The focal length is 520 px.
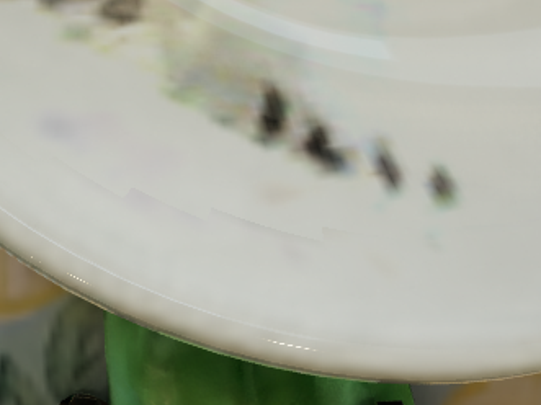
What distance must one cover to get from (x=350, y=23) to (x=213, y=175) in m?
0.065

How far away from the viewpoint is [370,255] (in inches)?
3.77

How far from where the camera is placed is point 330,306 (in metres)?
0.082

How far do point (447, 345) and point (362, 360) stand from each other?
15 millimetres

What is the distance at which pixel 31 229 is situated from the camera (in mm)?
71

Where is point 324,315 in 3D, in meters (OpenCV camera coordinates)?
(0.008, 0.018, 0.079)

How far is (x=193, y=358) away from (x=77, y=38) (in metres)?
0.082

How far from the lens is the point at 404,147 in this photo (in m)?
0.120

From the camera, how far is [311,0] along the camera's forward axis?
13.7 centimetres

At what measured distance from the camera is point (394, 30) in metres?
0.137

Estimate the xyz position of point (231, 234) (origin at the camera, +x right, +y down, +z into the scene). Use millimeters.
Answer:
(-7, 6, 91)

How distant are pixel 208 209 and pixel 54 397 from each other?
8.8 centimetres

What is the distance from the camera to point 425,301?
8.7 centimetres

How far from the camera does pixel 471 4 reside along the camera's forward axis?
0.141 metres

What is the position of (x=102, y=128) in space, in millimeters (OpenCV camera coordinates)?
(-34, -15, 99)

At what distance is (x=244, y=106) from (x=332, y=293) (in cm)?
5.3

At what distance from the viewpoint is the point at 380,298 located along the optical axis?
8.7 cm

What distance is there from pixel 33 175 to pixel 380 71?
9.1 centimetres
